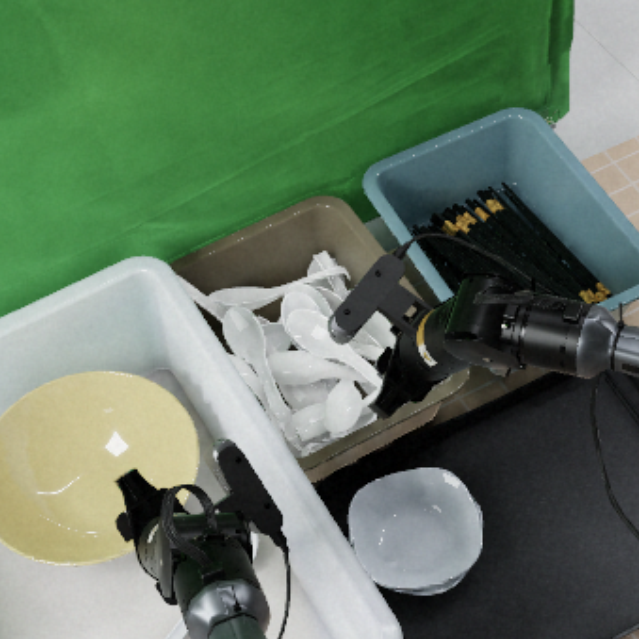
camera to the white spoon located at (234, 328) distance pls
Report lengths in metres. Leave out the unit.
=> 1.41
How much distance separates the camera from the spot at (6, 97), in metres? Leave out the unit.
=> 1.18
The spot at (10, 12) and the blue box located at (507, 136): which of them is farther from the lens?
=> blue box located at (507, 136)
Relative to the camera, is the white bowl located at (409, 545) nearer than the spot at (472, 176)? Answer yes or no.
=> yes
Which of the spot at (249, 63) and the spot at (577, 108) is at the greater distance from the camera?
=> spot at (577, 108)
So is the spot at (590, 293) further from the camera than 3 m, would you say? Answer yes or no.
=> no
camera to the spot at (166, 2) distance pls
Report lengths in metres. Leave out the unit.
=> 1.19
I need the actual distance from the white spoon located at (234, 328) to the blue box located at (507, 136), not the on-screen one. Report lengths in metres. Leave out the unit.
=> 0.39
